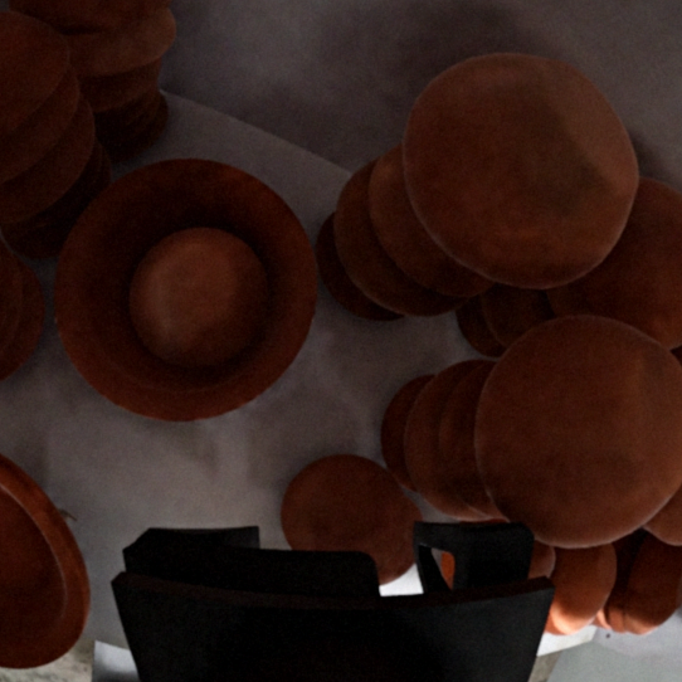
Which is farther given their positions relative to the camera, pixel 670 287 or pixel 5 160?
pixel 670 287

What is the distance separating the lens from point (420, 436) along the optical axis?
17.6 centimetres

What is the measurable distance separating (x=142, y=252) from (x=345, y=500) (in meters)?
0.155

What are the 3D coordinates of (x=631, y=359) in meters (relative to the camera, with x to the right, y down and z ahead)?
(0.083, 0.005, 0.091)

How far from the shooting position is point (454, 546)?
0.360 ft

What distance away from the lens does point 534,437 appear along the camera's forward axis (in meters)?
0.100

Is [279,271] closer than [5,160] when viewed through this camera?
No

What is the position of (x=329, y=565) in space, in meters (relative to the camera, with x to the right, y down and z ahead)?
(-0.003, 0.057, 0.088)

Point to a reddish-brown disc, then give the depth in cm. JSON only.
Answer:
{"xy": [349, 485], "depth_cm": 18.3}

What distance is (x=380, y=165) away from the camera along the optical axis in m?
0.153

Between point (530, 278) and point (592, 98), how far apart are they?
0.216ft

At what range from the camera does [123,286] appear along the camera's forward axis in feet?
0.547

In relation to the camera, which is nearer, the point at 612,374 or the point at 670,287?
the point at 612,374

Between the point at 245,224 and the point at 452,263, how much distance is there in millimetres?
98

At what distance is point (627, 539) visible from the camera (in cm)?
27.0

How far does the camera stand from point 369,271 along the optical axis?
0.170 meters

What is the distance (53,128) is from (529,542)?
0.666ft

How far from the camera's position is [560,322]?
0.388 ft
